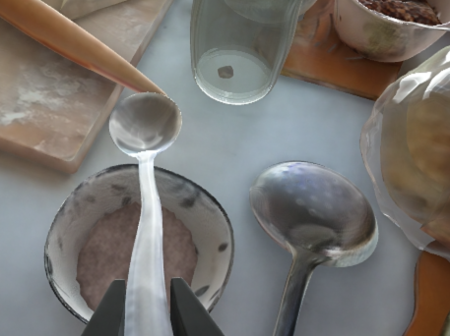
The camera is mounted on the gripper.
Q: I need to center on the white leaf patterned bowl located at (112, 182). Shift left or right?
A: Confirmed: left.
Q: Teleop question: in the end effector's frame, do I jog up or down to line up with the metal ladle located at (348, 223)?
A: The gripper should go down.
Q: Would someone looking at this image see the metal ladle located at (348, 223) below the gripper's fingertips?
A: No.
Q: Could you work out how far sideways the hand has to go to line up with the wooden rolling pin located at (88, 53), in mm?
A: Maybe 41 millimetres to the left.
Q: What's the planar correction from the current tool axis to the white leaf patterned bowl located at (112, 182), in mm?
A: Shift 20 millimetres to the left and 69 millimetres down.
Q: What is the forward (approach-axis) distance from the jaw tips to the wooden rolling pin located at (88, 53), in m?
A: About 0.281 metres along the axis.
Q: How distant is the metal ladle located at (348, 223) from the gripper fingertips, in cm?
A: That's about 22.6 centimetres.
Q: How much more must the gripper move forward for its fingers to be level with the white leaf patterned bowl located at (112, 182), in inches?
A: 7.0 inches more.
